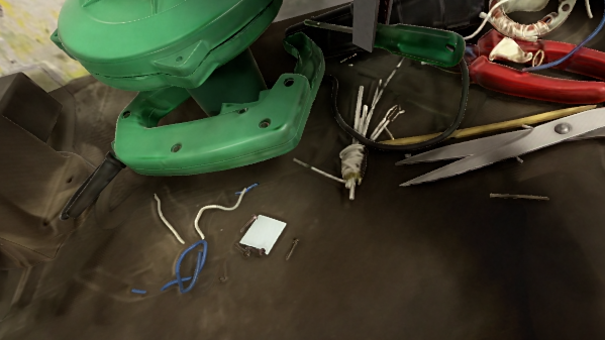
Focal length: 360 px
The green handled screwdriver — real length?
Probably 8.2 cm.
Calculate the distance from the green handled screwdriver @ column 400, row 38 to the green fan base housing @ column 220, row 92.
Close to 17.4 cm.
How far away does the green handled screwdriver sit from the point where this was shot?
It's roughly 31.1 cm from the lens.
